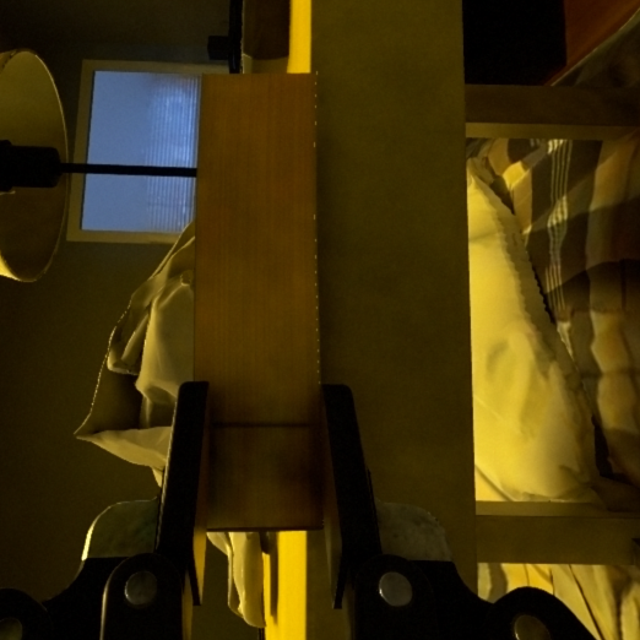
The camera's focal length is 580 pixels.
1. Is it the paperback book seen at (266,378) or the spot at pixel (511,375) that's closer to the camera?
The paperback book seen at (266,378) sits closer.
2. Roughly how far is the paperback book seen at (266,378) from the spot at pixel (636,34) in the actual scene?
The distance is about 74.1 cm.
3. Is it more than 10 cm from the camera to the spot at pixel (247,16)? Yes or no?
yes
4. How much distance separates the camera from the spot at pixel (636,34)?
The camera is 66.9 cm from the spot at pixel (636,34).
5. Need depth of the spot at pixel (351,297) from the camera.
I'd estimate 17.5 cm.
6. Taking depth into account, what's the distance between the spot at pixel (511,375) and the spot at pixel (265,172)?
Straight line: 79.2 cm.
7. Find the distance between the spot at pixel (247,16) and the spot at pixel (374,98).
13.8 cm or so.
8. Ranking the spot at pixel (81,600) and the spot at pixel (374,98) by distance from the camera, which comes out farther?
It would be the spot at pixel (374,98).
